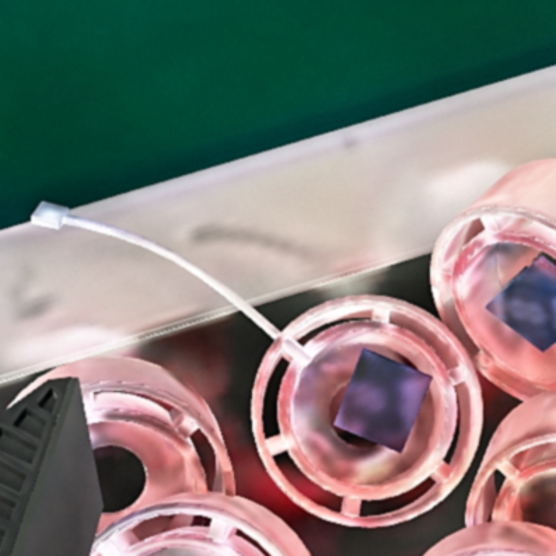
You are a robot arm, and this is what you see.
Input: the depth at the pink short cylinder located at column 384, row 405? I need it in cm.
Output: ~24.3cm
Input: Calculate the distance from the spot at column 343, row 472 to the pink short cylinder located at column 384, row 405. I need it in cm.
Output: ~2.2cm
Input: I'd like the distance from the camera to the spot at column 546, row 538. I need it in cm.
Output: ~21.9cm
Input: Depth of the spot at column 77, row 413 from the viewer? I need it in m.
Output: ~0.149m
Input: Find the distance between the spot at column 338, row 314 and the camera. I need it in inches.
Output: ~10.1in
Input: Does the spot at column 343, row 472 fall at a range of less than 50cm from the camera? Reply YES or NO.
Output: YES
